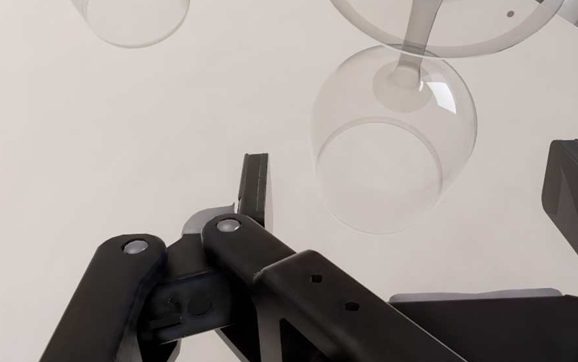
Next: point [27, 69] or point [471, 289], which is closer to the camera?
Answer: Measured from the camera, the closer of point [27, 69] and point [471, 289] is point [471, 289].
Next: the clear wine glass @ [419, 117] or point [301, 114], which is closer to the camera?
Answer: Measured from the camera, the closer of the clear wine glass @ [419, 117] and point [301, 114] is the clear wine glass @ [419, 117].
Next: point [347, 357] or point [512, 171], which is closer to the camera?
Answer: Measured from the camera, the closer of point [347, 357] and point [512, 171] is point [347, 357].
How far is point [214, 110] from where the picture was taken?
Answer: The distance from the camera to point [214, 110] comes out to 255 millimeters.
